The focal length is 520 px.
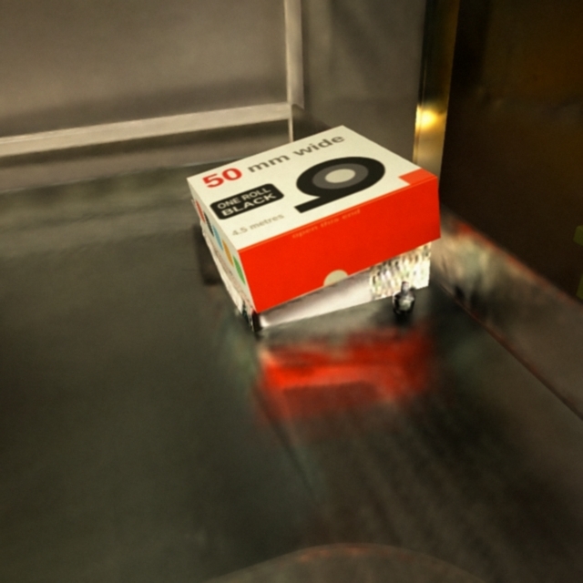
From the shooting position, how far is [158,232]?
0.57 m

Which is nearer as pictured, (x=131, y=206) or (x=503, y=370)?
(x=503, y=370)

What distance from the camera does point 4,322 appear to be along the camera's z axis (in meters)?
0.44

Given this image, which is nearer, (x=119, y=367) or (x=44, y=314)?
(x=119, y=367)

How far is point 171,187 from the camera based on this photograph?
0.68 metres

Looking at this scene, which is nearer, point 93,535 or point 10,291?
point 93,535

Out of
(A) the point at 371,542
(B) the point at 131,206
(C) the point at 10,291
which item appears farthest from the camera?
(B) the point at 131,206

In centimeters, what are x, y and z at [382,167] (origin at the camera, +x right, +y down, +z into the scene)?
(7.5, -10.3, 43.0)

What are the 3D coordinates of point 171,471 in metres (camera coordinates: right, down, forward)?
(-0.069, 0.104, 0.300)

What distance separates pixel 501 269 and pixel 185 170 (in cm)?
49.0

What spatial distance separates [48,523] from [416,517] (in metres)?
0.19

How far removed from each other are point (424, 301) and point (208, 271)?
200 millimetres

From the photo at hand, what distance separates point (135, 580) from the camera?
0.25 m

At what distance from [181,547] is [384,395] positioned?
0.506ft

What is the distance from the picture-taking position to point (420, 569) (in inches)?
9.59

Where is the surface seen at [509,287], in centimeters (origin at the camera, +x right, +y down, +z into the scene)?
(15.3, -0.3, 36.6)

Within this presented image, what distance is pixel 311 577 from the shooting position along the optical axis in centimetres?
24.3

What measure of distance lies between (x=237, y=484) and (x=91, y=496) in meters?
0.08

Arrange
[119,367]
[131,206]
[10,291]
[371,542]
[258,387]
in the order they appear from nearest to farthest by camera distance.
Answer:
[371,542] → [258,387] → [119,367] → [10,291] → [131,206]

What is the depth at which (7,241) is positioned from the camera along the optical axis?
564 mm

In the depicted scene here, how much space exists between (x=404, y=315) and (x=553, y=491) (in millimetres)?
170

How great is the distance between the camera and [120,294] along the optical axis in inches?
18.24

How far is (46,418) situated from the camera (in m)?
0.34
